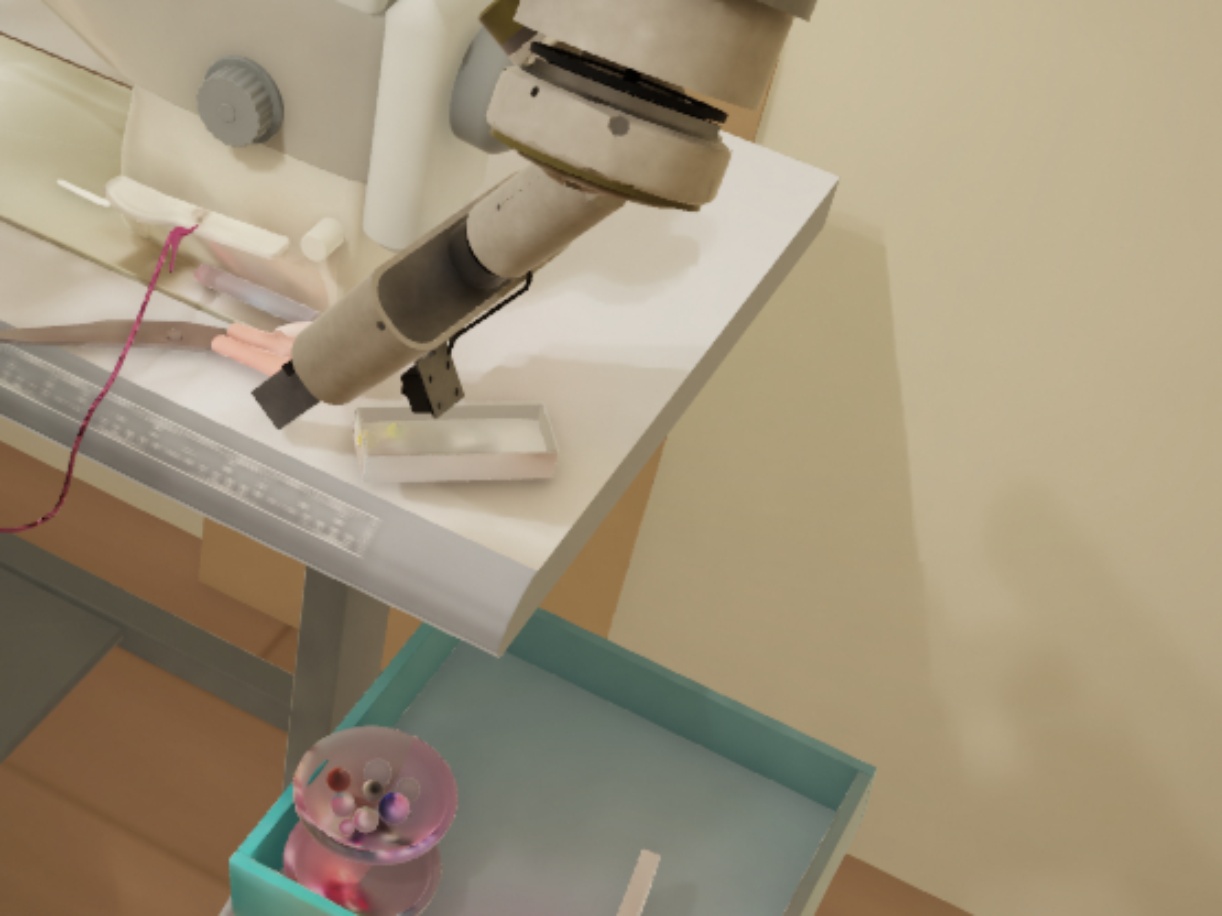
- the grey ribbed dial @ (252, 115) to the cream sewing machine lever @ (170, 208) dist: 9.0 cm
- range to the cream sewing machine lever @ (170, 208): 117.6 cm
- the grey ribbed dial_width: 5.3 cm
